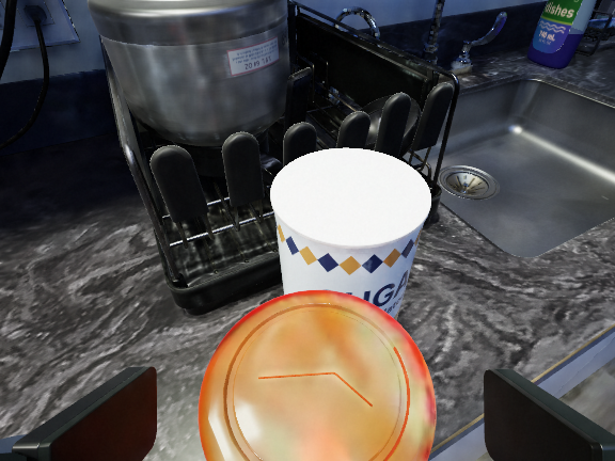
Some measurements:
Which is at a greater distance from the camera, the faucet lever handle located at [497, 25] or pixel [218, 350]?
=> The faucet lever handle located at [497, 25]
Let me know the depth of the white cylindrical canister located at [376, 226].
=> 14.3 cm
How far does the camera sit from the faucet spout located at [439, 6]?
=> 63.4 cm
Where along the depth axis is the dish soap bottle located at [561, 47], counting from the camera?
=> 74.3 cm
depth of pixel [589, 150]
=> 72.0 cm
